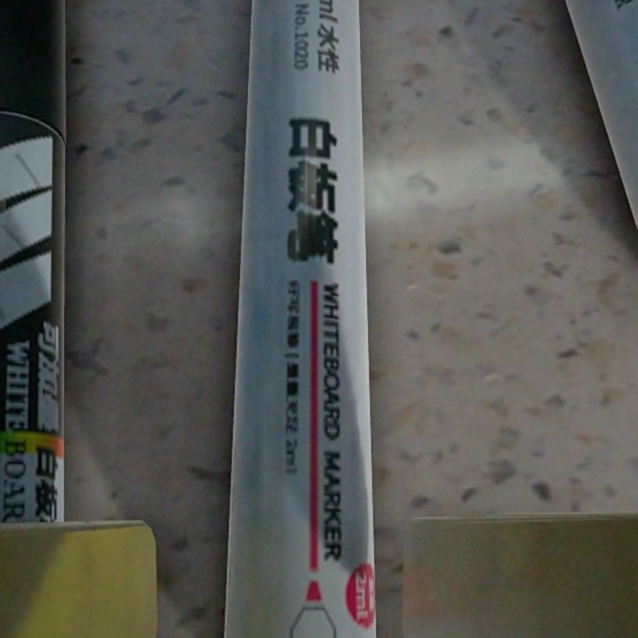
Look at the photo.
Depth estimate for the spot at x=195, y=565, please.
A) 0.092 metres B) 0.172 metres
A
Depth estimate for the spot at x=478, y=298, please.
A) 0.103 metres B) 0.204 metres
A
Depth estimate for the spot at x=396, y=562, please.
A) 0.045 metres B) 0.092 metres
B
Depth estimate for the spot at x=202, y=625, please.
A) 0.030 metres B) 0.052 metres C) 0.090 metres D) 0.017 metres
C
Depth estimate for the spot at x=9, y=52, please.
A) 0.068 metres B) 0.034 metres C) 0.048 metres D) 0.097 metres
D
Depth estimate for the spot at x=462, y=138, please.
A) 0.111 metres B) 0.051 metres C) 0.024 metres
A
